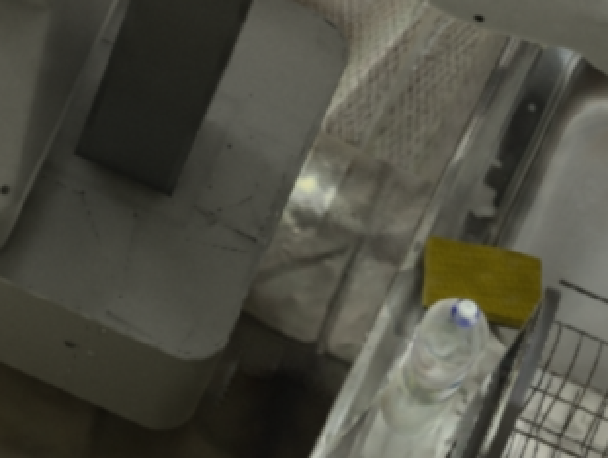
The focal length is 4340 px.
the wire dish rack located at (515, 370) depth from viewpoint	4.00 m
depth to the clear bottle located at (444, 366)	4.03 m
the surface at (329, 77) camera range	5.09 m
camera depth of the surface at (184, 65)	4.74 m
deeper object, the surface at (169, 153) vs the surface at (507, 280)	the surface at (169, 153)
